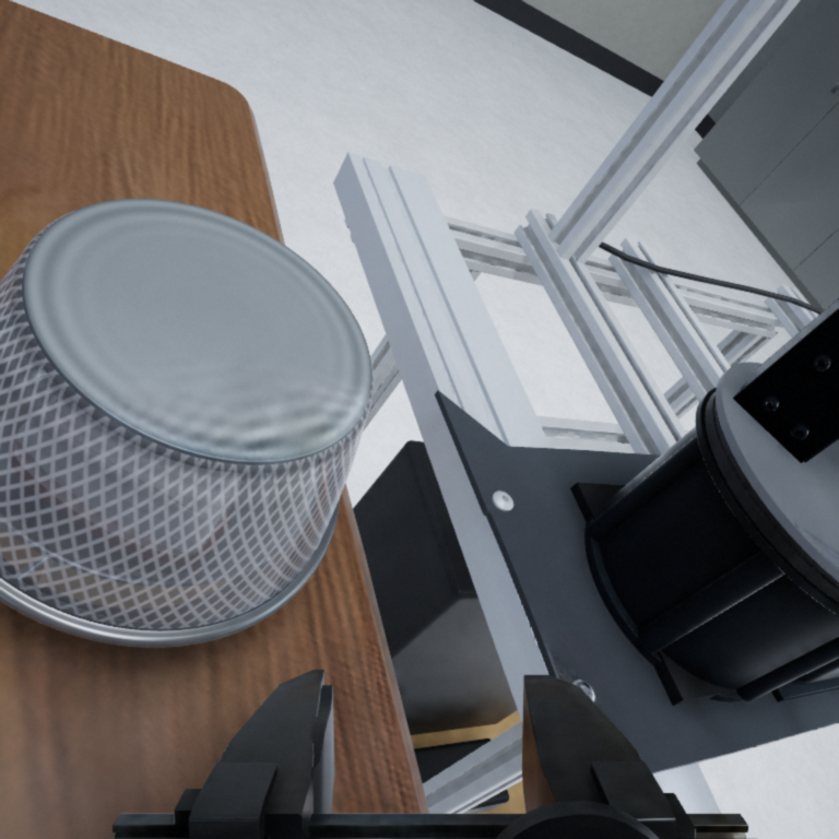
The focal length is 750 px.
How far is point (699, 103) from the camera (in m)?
0.377
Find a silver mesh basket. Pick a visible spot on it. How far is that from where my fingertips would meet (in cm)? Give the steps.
Where the fingertips would meet: at (427, 730), depth: about 16.2 cm
Silver mesh basket: at (166, 362), depth: about 15.6 cm
Forward = object depth - fingertip depth = 15.6 - 16.2 = -0.6 cm
Right of the fingertips: about -5.4 cm
Down from the fingertips: about -7.9 cm
Distance = sqrt(forward^2 + right^2 + down^2) = sqrt((-0.6)^2 + (-5.4)^2 + (-7.9)^2) = 9.6 cm
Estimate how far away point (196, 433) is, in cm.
14.8
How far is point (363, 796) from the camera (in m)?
0.207
